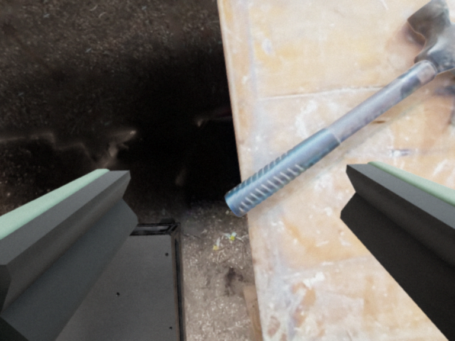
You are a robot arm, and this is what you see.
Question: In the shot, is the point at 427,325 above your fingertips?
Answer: no

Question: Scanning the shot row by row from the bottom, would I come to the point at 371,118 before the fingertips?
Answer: no

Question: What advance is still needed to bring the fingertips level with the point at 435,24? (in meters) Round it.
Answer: about 0.17m

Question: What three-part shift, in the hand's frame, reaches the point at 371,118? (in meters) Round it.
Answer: right 0.14m; up 0.01m; forward 0.15m

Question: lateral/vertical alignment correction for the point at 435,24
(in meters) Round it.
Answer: right 0.20m; up 0.10m

